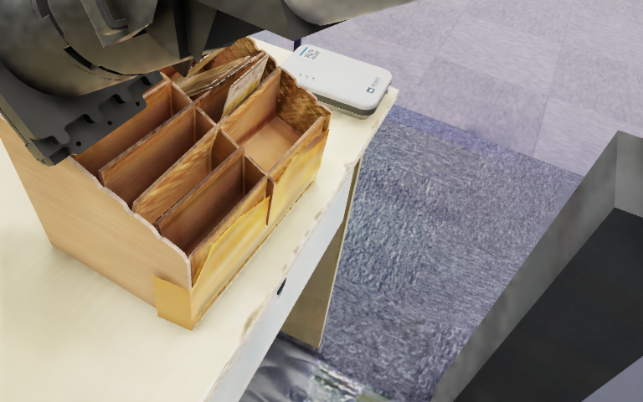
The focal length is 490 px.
Q: Could you check which is nearer to the camera, point (357, 320) or the card at (233, 98)?
Options: the card at (233, 98) | point (357, 320)
A: the card at (233, 98)
Q: What is the depth value of point (363, 130)?
Options: 1.03 m | 0.57 m
A: 0.57 m
Q: For point (460, 220) and point (479, 372), whose distance to the camera is larger?
Options: point (460, 220) | point (479, 372)
A: point (460, 220)
Q: What's the depth to point (357, 189)?
Options: 14.90 m | 7.01 m | 1.55 m | 3.30 m
A: 1.55 m
